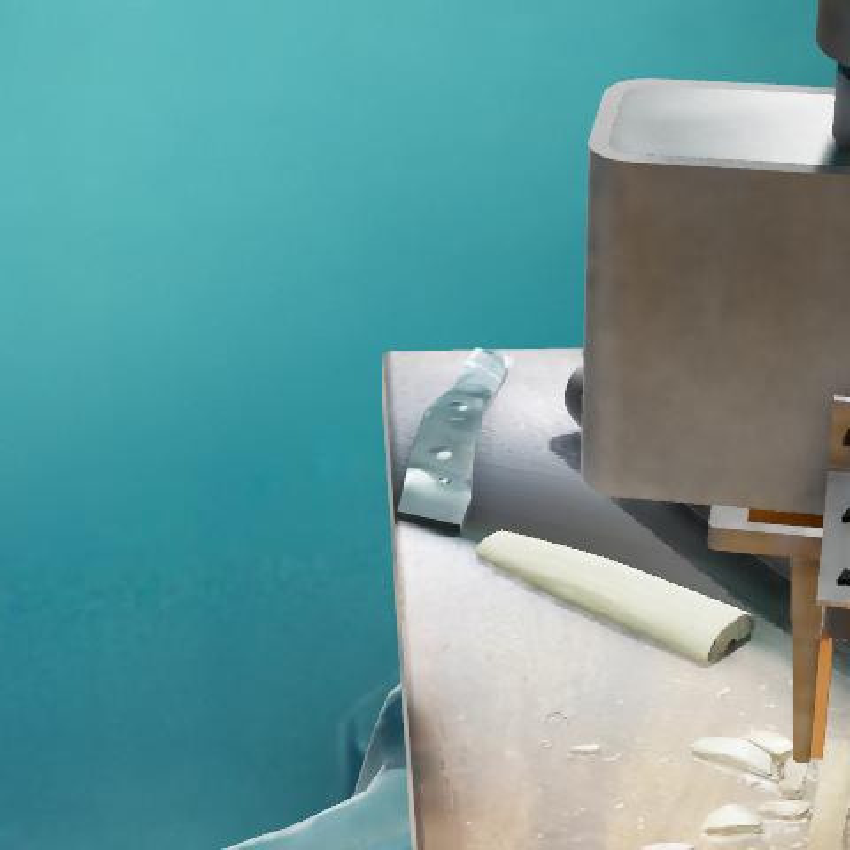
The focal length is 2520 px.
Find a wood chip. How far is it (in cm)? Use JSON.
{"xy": [716, 746], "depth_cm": 69.3}
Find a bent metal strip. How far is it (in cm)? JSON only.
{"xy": [450, 479], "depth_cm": 83.3}
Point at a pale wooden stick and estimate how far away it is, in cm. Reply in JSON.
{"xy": [702, 634], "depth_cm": 73.8}
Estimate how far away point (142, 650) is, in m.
1.547
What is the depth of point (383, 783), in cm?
142.5
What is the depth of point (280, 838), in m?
1.460
